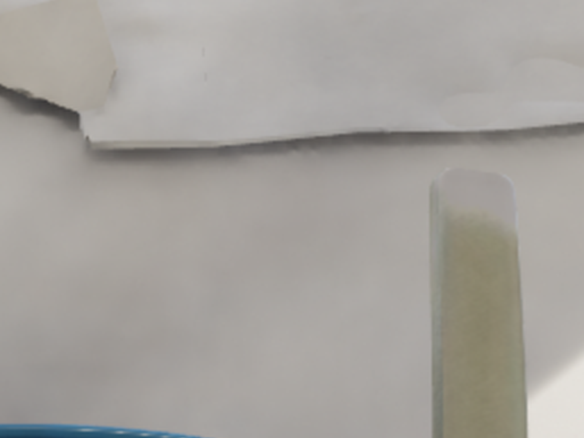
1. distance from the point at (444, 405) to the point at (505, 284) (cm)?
1.7
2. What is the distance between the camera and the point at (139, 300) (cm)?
51.3
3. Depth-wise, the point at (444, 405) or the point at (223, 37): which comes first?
point at (444, 405)
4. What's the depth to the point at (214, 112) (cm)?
54.6
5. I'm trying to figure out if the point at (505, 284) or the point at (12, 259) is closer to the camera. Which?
point at (505, 284)
